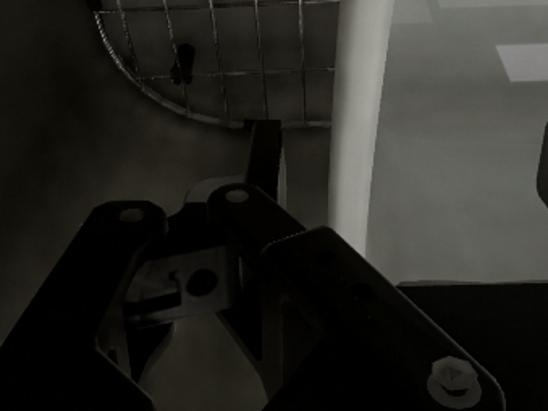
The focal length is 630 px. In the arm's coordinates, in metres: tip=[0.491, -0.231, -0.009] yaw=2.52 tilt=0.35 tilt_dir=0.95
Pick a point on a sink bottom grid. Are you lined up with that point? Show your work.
Sink bottom grid: at (177, 72)
Going straight down, the gripper lands at: (386, 23)
Gap right in the picture ≈ -0.109 m
Gap up in the picture ≈ -0.145 m
Picture right, in the arm's axes = (cos(yaw), sin(yaw)) = (cos(2.52), sin(2.52)) = (-0.813, 0.582)
Picture up, in the arm's axes = (-sin(yaw), cos(yaw)) = (-0.582, -0.813)
Move = gap right · picture right + gap up · picture up = -0.109 · (-0.813, 0.582) + (-0.145) · (-0.582, -0.813) = (0.173, 0.054) m
Target = tip + move = (0.491, -0.231) + (0.173, 0.054) = (0.664, -0.177) m
Length of the move = √(0.173² + 0.054²) = 0.181 m
Lined up (within 0.02 m)? 0.181 ≥ 0.02, so no
